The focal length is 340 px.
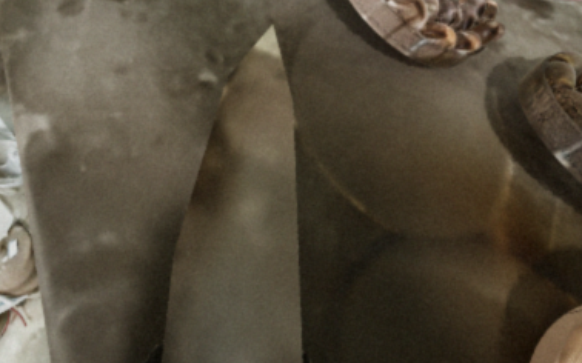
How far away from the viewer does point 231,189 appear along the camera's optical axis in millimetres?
104

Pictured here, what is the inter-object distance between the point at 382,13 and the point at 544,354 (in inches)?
7.37

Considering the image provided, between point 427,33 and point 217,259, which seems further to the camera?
point 427,33

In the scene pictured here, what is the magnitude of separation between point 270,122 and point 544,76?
0.601 ft

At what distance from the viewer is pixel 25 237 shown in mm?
712

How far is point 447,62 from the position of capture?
0.818 ft

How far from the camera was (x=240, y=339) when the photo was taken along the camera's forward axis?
0.082 m

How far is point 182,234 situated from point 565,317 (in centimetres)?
17.9

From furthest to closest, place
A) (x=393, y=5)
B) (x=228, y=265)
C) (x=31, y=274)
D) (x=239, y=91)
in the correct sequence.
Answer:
(x=31, y=274), (x=393, y=5), (x=239, y=91), (x=228, y=265)

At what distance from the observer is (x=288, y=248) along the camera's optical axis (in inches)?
3.79

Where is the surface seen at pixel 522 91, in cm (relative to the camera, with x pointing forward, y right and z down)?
(23.2, 13.1, -5.4)

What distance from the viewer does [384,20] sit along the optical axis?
0.221 metres

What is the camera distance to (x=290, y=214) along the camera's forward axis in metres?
0.102

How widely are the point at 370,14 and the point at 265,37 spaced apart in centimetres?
10.4

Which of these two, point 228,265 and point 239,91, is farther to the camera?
point 239,91

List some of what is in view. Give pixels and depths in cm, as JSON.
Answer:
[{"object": "pointed flat blade", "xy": [236, 236], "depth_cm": 9.6}]

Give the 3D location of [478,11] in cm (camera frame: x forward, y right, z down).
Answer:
(26.4, 12.3, -11.8)

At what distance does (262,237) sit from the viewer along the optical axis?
97 mm
